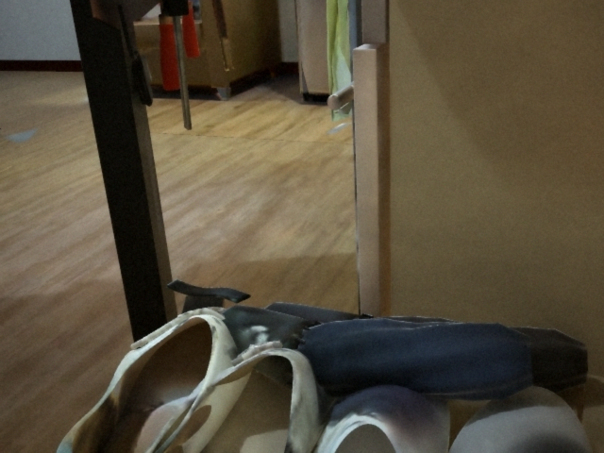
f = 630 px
Operator: The spot at pixel (408, 144) vs the spot at pixel (372, 444), which is nearer the lens?
[a] the spot at pixel (372, 444)
[b] the spot at pixel (408, 144)
Robot: a
Operator: I want to know how far the spot at pixel (463, 295) is from the camera.
[a] 19.5 inches
[b] 9.1 inches
Robot: a
Operator: Going by depth from the camera, is the spot at pixel (422, 181) the nearer one relative to the spot at pixel (9, 328)?
[a] Yes
[b] No
Robot: a
Operator: So how far away from us is the spot at pixel (404, 374) in this picture?
[a] 23.4 inches
[b] 15.0 inches
Robot: b
